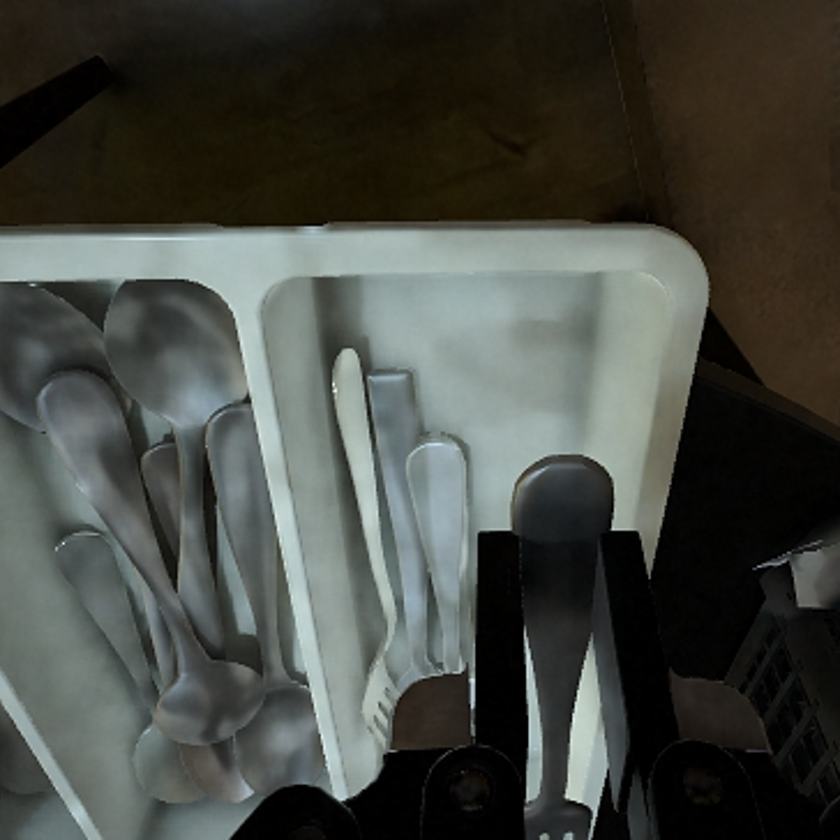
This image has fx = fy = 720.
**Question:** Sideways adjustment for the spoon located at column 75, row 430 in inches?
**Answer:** left 4.9 inches

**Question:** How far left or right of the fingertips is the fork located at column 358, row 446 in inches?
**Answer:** left 1.9 inches

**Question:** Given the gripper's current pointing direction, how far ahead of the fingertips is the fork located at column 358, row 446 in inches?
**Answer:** 2.8 inches

